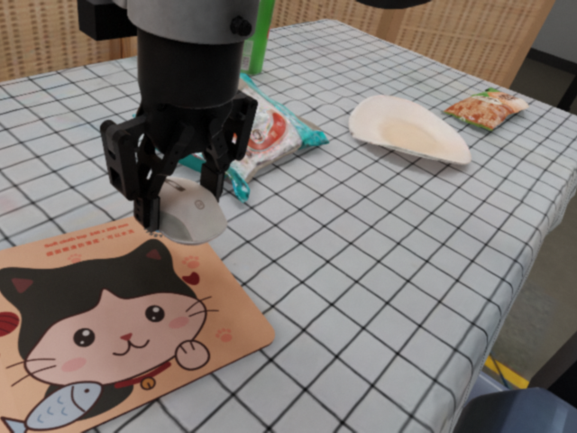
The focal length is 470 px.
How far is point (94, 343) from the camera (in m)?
0.390
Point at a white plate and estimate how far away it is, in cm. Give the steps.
Pixel: (416, 135)
Edges: (352, 111), (465, 142)
Apparent size = √((465 − 352)² + (142 − 111)²) = 117 px
True size ≈ 19.6 cm
Depth = focal length × true size ÷ apparent size = 470 × 19.6 ÷ 117 = 78.7 cm
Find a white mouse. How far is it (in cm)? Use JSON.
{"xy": [196, 212], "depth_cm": 39.9}
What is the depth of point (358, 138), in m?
0.733
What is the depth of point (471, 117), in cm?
85.2
